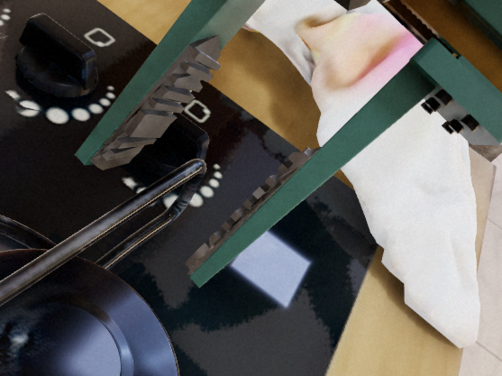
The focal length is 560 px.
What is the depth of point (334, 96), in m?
0.27
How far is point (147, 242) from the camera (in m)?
0.21
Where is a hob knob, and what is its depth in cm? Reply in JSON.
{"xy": [60, 73], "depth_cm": 22.8}
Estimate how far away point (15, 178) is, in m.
0.20
